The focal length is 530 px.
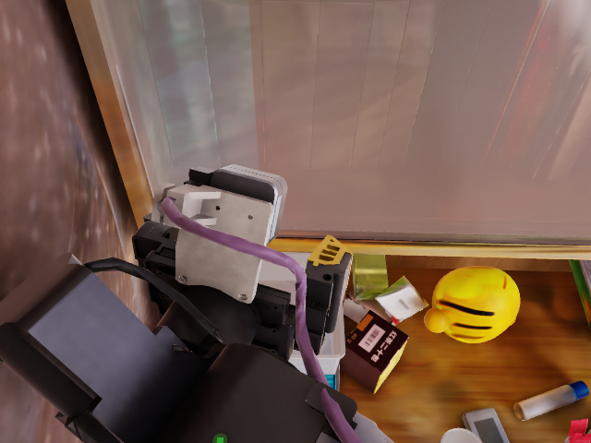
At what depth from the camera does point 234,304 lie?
1.077ft

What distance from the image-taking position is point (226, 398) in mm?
223

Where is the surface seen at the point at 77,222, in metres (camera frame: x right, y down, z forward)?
(-0.160, 0.001, 0.390)

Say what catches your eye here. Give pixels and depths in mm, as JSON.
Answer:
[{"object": "white tube", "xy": [548, 402], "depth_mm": 852}]

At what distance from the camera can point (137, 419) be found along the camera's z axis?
0.242 m

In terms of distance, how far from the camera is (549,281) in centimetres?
103.2

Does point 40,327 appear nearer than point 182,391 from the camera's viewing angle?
Yes

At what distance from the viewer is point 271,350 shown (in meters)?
0.358

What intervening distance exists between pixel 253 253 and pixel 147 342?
6.9 centimetres

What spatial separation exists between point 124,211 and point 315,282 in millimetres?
321

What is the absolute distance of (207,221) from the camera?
0.302 metres

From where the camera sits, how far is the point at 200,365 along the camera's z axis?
0.267m

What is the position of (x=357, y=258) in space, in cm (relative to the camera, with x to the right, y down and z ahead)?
(11.0, 6.6, 94.5)

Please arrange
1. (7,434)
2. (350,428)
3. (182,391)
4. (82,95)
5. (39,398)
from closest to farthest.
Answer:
1. (350,428)
2. (182,391)
3. (7,434)
4. (39,398)
5. (82,95)

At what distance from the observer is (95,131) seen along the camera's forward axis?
47.6cm

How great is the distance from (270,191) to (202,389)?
11.7 centimetres

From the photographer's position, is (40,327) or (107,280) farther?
(107,280)

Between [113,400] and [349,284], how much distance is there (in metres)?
0.799
